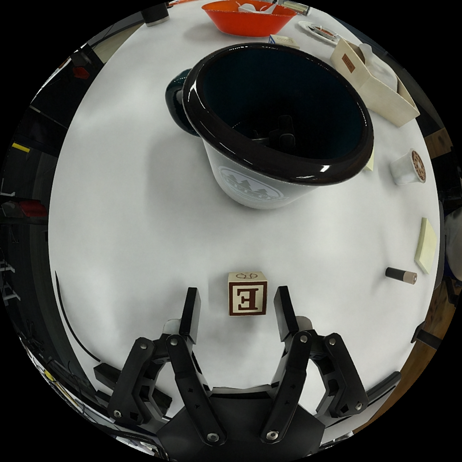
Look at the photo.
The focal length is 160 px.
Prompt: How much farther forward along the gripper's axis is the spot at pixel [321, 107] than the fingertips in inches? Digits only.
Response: 1.7

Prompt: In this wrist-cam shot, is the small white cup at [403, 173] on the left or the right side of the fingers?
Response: right

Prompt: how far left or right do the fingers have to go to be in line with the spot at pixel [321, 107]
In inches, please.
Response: right 2.4

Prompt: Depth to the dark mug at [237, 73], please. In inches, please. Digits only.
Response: 2.8

